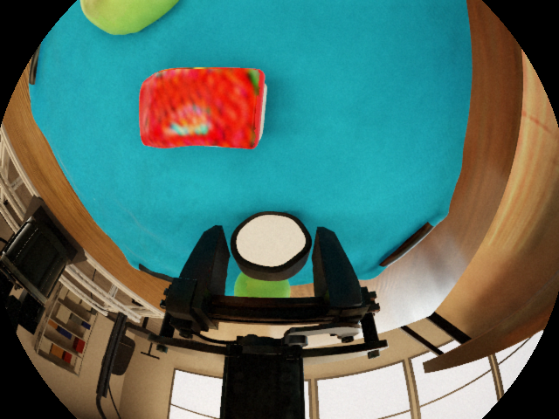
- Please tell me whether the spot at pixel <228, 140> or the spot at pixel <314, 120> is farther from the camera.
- The spot at pixel <314, 120>
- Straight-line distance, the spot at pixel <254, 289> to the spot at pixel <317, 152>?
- Roughly 9 cm
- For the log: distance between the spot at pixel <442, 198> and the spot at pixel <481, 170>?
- Roughly 5 cm
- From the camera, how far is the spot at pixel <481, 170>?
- Roughly 10 cm
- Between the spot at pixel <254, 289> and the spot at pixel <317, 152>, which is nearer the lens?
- The spot at pixel <317, 152>
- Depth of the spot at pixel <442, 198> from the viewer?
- Roughly 11 cm
